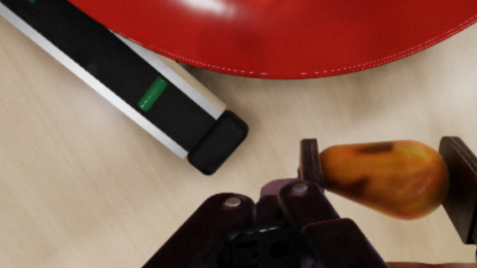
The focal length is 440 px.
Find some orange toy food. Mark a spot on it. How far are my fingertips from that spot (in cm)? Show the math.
Where the fingertips would meet: pixel (376, 158), depth: about 16.6 cm
Orange toy food: pixel (356, 177), depth: about 15.0 cm
Forward = object depth - fingertip depth = 15.0 - 16.6 = -1.6 cm
Right of the fingertips: about -1.0 cm
Down from the fingertips: about 0.7 cm
Straight-line distance = sqrt(forward^2 + right^2 + down^2) = sqrt((-1.6)^2 + (-1.0)^2 + 0.7^2) = 2.0 cm
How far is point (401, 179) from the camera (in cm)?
14.3
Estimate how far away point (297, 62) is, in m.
0.175
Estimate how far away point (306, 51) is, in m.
0.175
